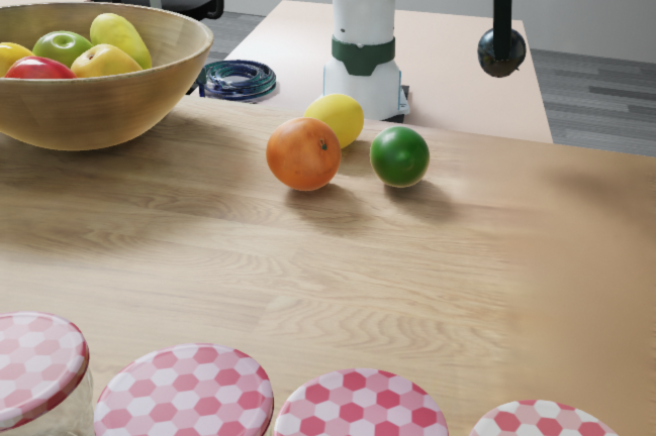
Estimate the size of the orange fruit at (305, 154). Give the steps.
Real span ~ 7.6 cm
Edge pixels: (277, 127), (330, 179)
Span in pixels = sqrt((330 - 277)**2 + (179 - 127)**2) = 74 px
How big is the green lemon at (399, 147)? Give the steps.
Real span ~ 6.5 cm
Edge pixels: (399, 126), (399, 187)
Span in pixels = 187 - 126 = 61 px
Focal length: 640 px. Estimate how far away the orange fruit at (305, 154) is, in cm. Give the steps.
Depth = focal length * real span / span in pixels = 640 * 7.6 / 74 = 65.7 cm
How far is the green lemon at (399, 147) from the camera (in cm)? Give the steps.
Depth = focal length * real span / span in pixels = 640 * 6.5 / 61 = 68.2 cm
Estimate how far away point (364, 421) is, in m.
0.325
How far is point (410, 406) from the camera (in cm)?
33.5
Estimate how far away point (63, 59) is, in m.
0.749
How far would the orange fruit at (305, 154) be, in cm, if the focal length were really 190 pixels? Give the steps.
Depth = focal length * real span / span in pixels = 190 * 7.6 / 74 = 19.5 cm
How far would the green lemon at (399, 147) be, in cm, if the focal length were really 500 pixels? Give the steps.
Depth = focal length * real span / span in pixels = 500 * 6.5 / 61 = 53.3 cm
